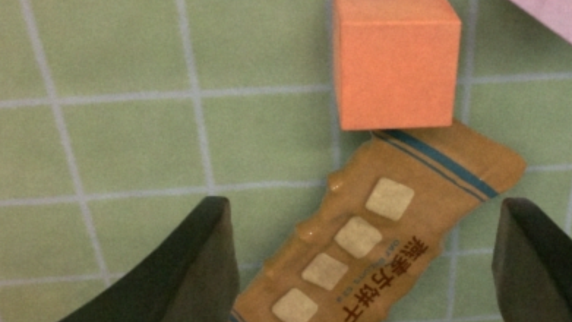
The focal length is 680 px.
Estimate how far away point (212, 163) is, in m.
0.252
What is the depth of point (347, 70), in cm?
19.9
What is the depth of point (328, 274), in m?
0.267
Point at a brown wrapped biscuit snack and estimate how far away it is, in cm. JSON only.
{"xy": [310, 283], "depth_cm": 26.9}
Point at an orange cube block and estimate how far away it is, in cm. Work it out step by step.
Location: (391, 75)
Edge pixels: (333, 57), (457, 57)
Span in the image = 457 - 333 = 124 px
True span ≈ 3.8 cm
Depth = focal length × true span / span in the image = 680 × 3.8 / 124 = 20.8 cm
